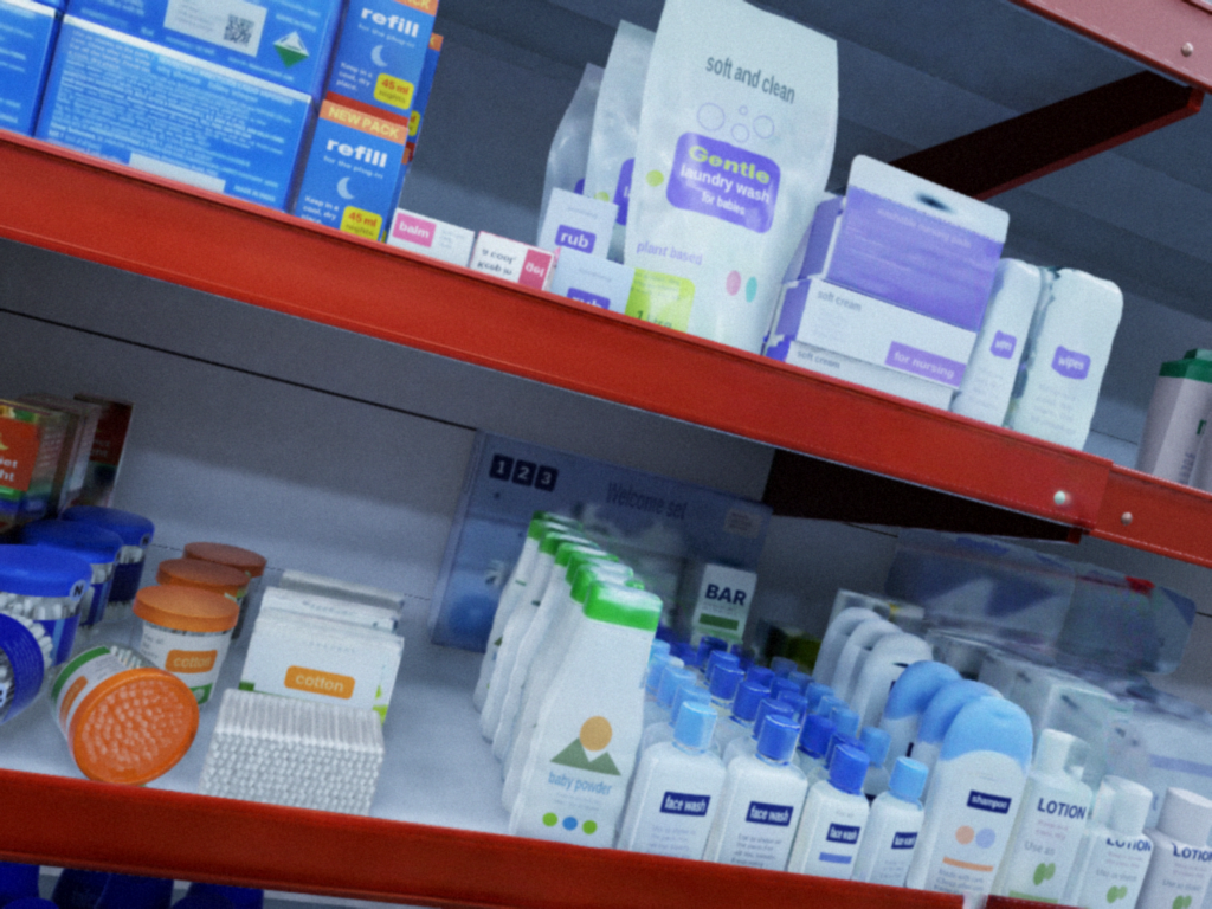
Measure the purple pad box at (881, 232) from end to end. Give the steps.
Real size ≈ 12.6 cm
Edges: (815, 212), (996, 267)
Size in pixels = √((996 − 815)² + (267 − 212)²) = 189 px
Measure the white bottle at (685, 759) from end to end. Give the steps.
Real size ≈ 9.9 cm
Edges: (658, 854), (701, 703)
Size in pixels = √((701 − 658)² + (854 − 703)²) = 157 px
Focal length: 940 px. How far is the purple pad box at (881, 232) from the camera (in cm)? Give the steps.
Depth = focal length × real size / size in pixels = 940 × 12.6 / 189 = 62.7 cm
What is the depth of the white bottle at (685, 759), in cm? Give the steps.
Depth = focal length × real size / size in pixels = 940 × 9.9 / 157 = 59.3 cm
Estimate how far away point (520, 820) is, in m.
0.58
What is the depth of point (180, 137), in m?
0.48
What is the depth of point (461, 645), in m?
0.98
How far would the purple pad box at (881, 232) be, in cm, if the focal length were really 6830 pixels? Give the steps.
Depth = focal length × real size / size in pixels = 6830 × 12.6 / 189 = 455.3 cm
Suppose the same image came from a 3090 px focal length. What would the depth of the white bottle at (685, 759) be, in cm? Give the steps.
Depth = focal length × real size / size in pixels = 3090 × 9.9 / 157 = 194.8 cm
